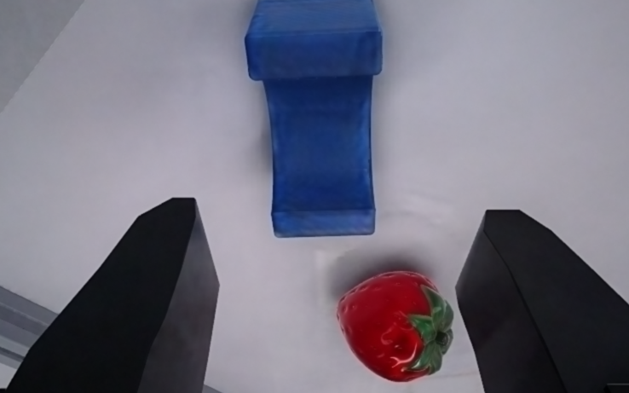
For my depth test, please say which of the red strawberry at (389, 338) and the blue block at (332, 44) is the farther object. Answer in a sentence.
Between the red strawberry at (389, 338) and the blue block at (332, 44), the greater distance from the camera belongs to the red strawberry.
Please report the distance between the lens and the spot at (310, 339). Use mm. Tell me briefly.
The depth of the spot at (310, 339) is 215 millimeters.
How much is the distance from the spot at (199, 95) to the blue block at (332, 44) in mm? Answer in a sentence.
Measured in 3D, the distance from the spot at (199, 95) to the blue block at (332, 44) is 56 millimeters.
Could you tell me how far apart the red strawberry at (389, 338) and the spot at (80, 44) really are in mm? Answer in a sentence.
The real-world distance between the red strawberry at (389, 338) and the spot at (80, 44) is approximately 132 millimeters.
